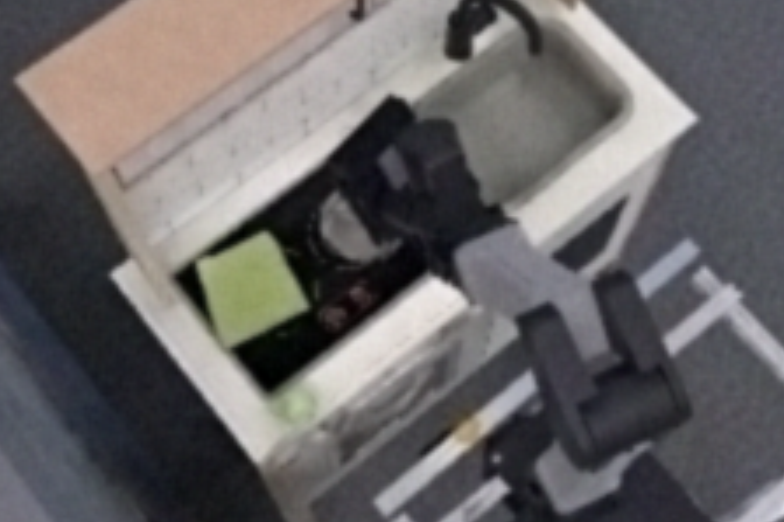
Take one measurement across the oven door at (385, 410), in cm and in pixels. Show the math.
Real span ≈ 31.7 cm
Edges: (295, 483), (489, 327)
Span in the image = √((489 − 295)² + (483 − 327)²) = 249 px
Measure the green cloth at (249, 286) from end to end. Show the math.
Real span ≈ 10.3 cm
Edges: (206, 308), (290, 266)
Span in the image = √((290 − 206)² + (308 − 266)²) = 94 px
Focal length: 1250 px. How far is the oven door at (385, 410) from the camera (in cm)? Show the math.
Distance from the camera = focal length × real span / span in the image = 1250 × 31.7 / 249 = 159.1 cm
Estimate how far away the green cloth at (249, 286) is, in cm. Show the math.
Distance from the camera = focal length × real span / span in the image = 1250 × 10.3 / 94 = 137.0 cm
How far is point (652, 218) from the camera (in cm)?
214.8
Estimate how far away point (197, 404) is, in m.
2.05
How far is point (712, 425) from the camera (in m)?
2.04
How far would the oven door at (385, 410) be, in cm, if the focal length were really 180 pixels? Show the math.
Distance from the camera = focal length × real span / span in the image = 180 × 31.7 / 249 = 22.9 cm
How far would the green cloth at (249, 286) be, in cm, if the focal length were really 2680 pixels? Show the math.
Distance from the camera = focal length × real span / span in the image = 2680 × 10.3 / 94 = 293.7 cm
